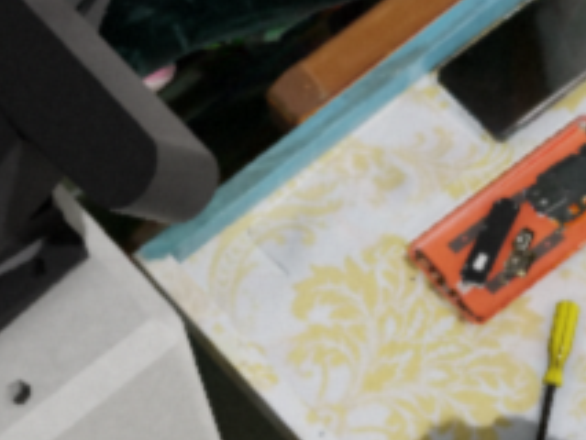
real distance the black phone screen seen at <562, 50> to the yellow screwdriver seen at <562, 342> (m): 0.2
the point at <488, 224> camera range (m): 1.6
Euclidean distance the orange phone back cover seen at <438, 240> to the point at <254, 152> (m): 0.6
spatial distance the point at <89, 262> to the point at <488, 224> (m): 0.8
